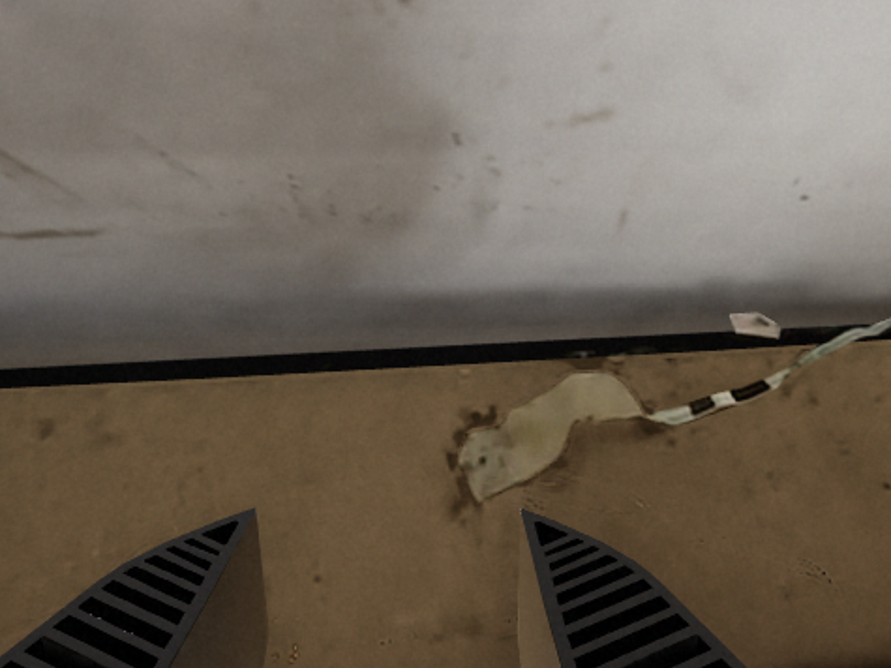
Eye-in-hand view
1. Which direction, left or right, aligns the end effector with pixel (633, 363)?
right
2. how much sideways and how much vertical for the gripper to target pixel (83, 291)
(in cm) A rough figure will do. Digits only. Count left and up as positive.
10, 2
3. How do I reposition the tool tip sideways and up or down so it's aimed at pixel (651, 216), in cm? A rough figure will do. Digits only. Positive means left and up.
-6, 4
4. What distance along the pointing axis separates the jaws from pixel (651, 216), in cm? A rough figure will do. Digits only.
8
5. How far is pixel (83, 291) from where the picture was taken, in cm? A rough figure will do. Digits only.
19
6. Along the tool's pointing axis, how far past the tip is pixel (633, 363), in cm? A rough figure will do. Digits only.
8
